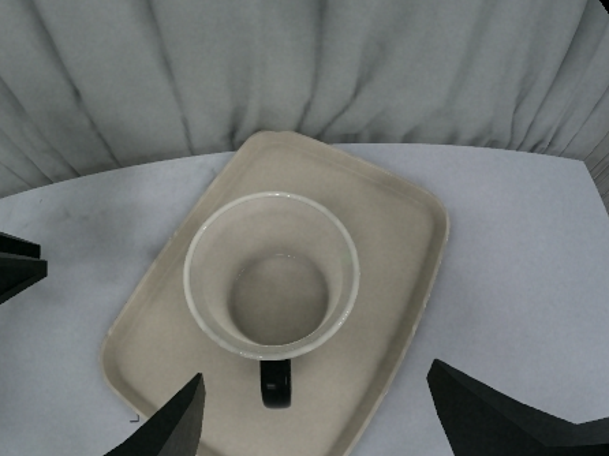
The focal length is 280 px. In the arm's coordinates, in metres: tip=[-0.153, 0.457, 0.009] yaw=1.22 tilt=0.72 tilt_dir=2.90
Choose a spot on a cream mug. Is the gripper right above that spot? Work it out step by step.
Cream mug: pixel (261, 280)
Spot straight below the gripper: (310, 372)
Gap right in the image ≈ -0.031 m
Gap up in the image ≈ 0.062 m
Image right, in the arm's axes = (cos(yaw), sin(yaw)) = (cos(1.22), sin(1.22)) = (0.344, 0.939)
Image up, in the arm's axes = (-sin(yaw), cos(yaw)) = (-0.939, 0.344)
Move = gap right · image right + gap up · image up = -0.031 · (0.344, 0.939) + 0.062 · (-0.939, 0.344) = (-0.069, -0.008) m
Goal = tip + move = (-0.153, 0.457) + (-0.069, -0.008) = (-0.222, 0.449) m
Distance to move = √((-0.069)² + (-0.008)²) = 0.069 m
Lined up (within 0.02 m)? 0.069 ≥ 0.02, so no
